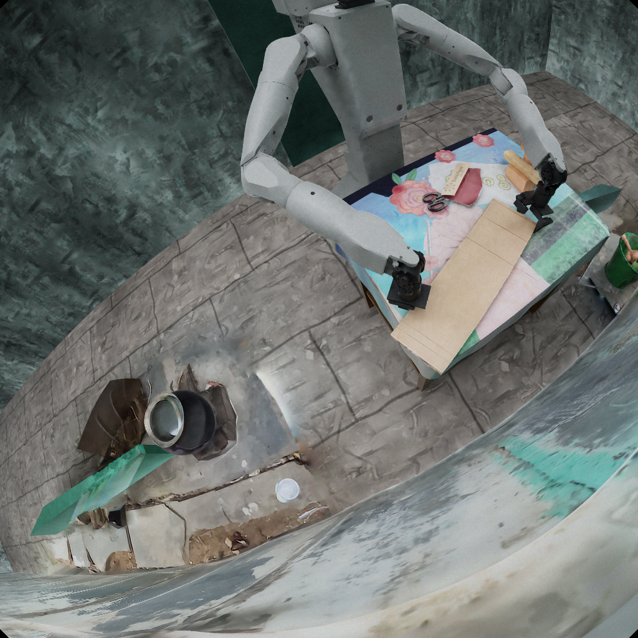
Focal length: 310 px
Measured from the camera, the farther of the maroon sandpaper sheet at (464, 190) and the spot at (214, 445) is the spot at (214, 445).
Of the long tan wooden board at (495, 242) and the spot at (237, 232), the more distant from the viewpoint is the spot at (237, 232).
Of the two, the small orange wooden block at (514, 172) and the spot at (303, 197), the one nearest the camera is the spot at (303, 197).
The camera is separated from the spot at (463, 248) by eighty-five centimetres.
